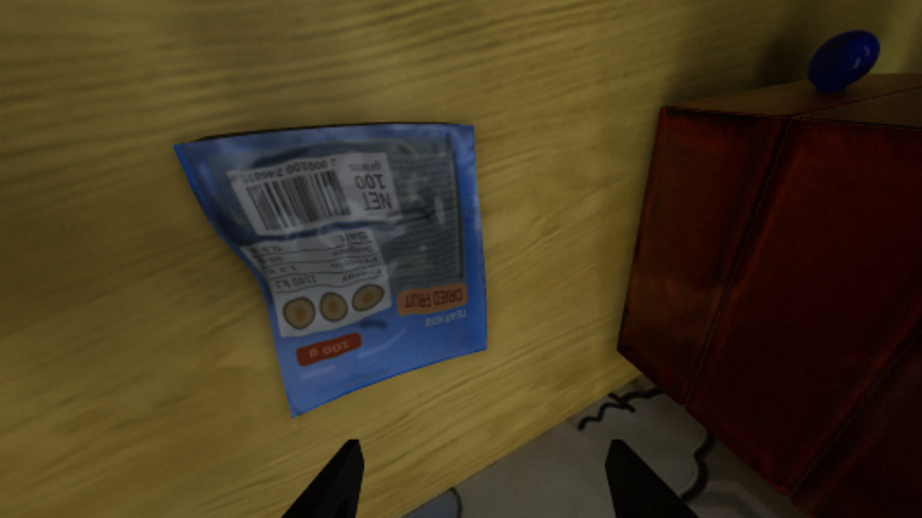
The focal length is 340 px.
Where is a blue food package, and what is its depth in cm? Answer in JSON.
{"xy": [354, 318], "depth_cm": 19.1}
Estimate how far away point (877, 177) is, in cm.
13.9
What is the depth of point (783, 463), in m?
0.208
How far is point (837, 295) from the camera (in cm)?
16.2
